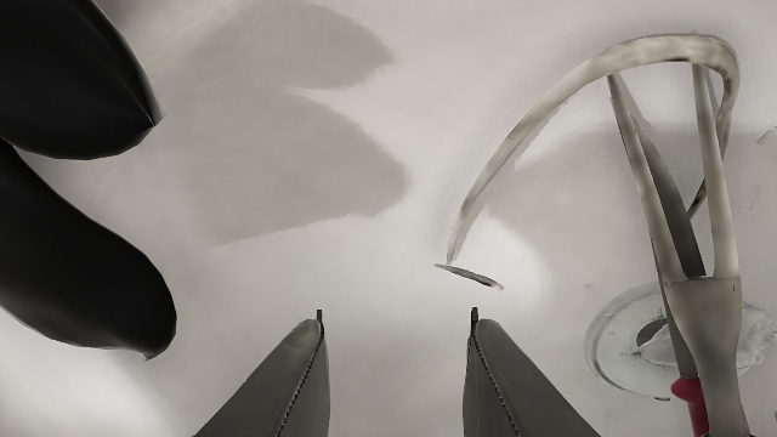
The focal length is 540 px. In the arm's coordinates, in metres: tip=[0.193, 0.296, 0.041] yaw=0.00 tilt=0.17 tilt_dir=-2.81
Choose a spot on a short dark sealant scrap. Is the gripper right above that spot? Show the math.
Short dark sealant scrap: pixel (470, 274)
Going straight down, the gripper lands at: (433, 162)
Offset right in the image ≈ 0.013 m
Offset up in the image ≈ -0.045 m
Image right, in the arm's axes = (cos(yaw), sin(yaw)) = (cos(0.00), sin(0.00)) = (1.000, 0.000)
Image up, in the arm's axes = (-sin(yaw), cos(yaw)) = (0.000, 1.000)
Move = offset right × image right + offset up × image up = 0.013 × (1.000, 0.000) + (-0.045) × (0.000, 1.000) = (0.013, -0.045) m
New position = tip + move = (0.193, 0.296) + (0.013, -0.045) = (0.206, 0.251) m
Length of the move = √(0.013² + (-0.045)²) = 0.047 m
Lined up (within 0.02 m)? 0.047 ≥ 0.02, so no
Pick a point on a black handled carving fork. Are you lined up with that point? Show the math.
Black handled carving fork: pixel (719, 298)
Going straight down, the gripper lands at: (433, 162)
Offset right in the image ≈ 0.080 m
Offset up in the image ≈ -0.031 m
Image right, in the arm's axes = (cos(yaw), sin(yaw)) = (cos(0.00), sin(0.00)) = (1.000, 0.000)
Image up, in the arm's axes = (-sin(yaw), cos(yaw)) = (0.000, 1.000)
Move = offset right × image right + offset up × image up = 0.080 × (1.000, 0.000) + (-0.031) × (0.000, 1.000) = (0.080, -0.031) m
New position = tip + move = (0.193, 0.296) + (0.080, -0.031) = (0.273, 0.265) m
Length of the move = √(0.080² + (-0.031)²) = 0.086 m
Lined up (within 0.02 m)? 0.086 ≥ 0.02, so no
